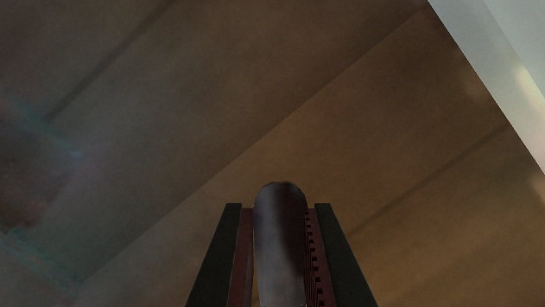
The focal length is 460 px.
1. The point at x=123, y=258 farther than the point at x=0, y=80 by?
0.057 m
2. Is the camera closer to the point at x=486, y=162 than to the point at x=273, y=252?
No
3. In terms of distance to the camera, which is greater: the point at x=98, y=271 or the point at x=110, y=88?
The point at x=98, y=271
